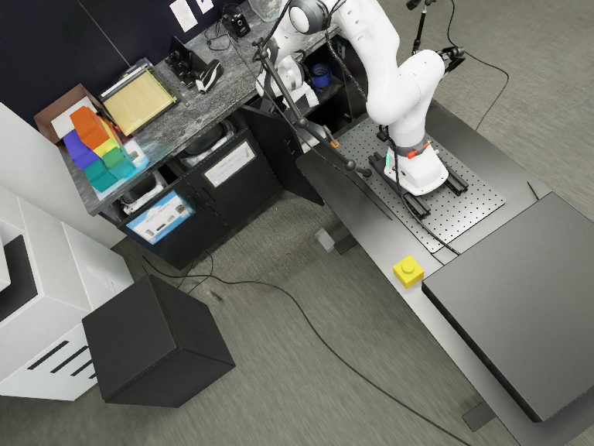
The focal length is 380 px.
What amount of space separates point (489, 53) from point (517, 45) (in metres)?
0.182

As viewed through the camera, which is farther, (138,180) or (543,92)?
(543,92)

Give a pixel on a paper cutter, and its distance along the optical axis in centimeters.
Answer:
[134, 107], 182.7 centimeters

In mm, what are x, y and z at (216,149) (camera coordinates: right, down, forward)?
(-399, -361, 1874)

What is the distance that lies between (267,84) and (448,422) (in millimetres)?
1611

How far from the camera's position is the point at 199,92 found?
182.8 centimetres

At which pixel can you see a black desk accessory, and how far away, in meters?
[182,67], 1.885 meters

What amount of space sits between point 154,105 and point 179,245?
0.765 metres

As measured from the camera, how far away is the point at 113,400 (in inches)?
61.76

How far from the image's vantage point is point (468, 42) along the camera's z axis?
2670 millimetres

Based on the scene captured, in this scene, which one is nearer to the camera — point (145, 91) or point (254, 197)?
point (145, 91)

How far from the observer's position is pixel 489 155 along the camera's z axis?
4.395ft

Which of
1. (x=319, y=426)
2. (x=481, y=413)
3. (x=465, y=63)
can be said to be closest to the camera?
(x=481, y=413)

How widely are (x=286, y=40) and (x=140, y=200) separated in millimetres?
1089

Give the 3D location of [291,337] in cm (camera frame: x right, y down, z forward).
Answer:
(-2.7, 61.7, 203.9)

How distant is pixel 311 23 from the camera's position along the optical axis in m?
0.998

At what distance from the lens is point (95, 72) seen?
74.26 inches

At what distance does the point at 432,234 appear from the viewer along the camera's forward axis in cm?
122.4

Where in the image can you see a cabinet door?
(177, 219)

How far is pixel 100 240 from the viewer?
8.464ft
